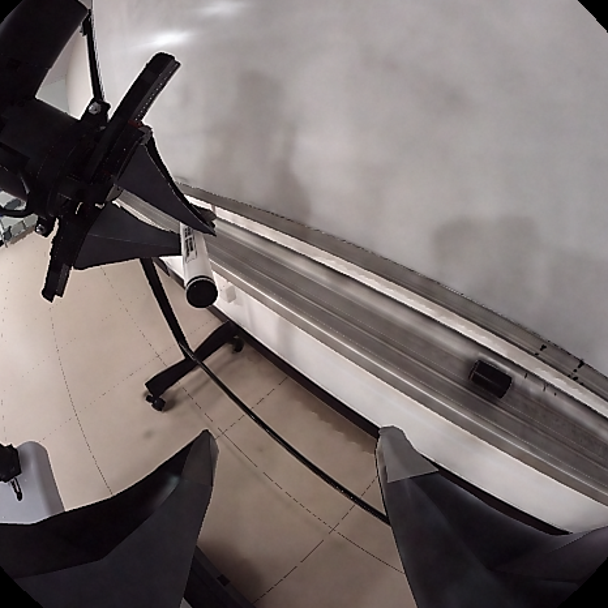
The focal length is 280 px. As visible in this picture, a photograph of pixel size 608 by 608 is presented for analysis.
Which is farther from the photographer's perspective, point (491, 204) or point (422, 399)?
point (422, 399)

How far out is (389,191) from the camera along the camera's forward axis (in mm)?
181

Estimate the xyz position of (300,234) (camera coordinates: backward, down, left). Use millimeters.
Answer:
(-270, -69, 3)

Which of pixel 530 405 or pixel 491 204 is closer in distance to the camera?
pixel 491 204

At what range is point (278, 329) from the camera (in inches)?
44.53

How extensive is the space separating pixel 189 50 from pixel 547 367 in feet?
2.627

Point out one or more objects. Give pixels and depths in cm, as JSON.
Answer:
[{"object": "white marker", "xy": [195, 274], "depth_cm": 12.2}]

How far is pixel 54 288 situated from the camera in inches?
5.41

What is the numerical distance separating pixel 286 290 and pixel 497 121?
215mm

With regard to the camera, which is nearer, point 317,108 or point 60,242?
point 60,242

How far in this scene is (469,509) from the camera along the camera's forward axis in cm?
4.0

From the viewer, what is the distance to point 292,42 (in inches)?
5.69

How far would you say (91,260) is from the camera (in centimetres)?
12.4

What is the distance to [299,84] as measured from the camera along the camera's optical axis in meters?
0.168

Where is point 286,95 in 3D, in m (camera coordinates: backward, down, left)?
(-0.182, -0.169, 0.014)

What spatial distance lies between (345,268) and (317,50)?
57.5 centimetres

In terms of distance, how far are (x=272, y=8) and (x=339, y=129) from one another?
4.95 inches

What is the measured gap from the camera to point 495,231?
0.467ft
